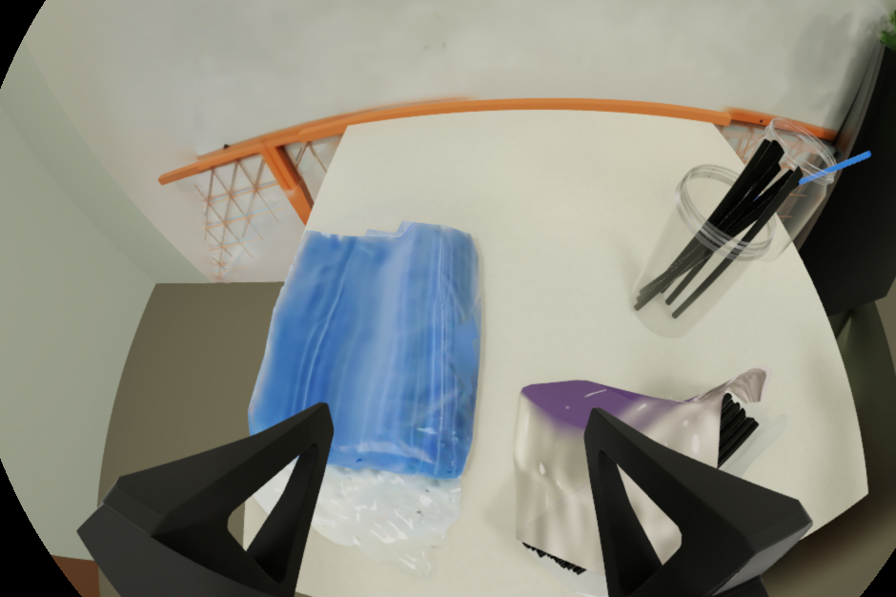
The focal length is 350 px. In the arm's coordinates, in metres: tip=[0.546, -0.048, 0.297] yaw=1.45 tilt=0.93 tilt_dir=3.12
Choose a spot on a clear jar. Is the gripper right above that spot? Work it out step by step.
Clear jar: pixel (682, 281)
Spot straight below the gripper: (491, 460)
Offset right in the picture ≈ 0.181 m
Offset up in the picture ≈ 0.138 m
Picture right, in the arm's axes = (cos(yaw), sin(yaw)) = (cos(1.45), sin(1.45)) = (0.121, 0.993)
Picture up, in the arm's axes = (-sin(yaw), cos(yaw)) = (-0.993, 0.121)
Move = offset right * picture right + offset up * picture up = 0.181 * (0.121, 0.993) + 0.138 * (-0.993, 0.121) = (-0.115, 0.196) m
New position = tip + move = (0.546, -0.048) + (-0.115, 0.196) = (0.431, 0.148) m
Length of the move = sqrt((-0.115)^2 + 0.196^2) = 0.227 m
Lined up (within 0.02 m)? 0.227 >= 0.02, so no
